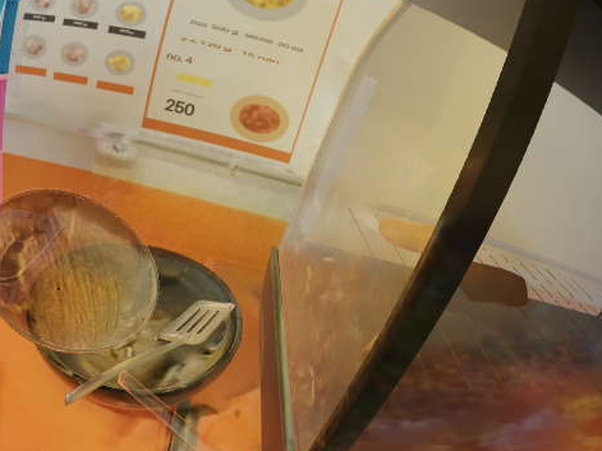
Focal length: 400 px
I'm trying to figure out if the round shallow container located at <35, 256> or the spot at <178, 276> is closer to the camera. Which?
round shallow container located at <35, 256>
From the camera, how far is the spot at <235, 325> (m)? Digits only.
0.604
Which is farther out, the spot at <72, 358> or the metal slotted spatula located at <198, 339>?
metal slotted spatula located at <198, 339>
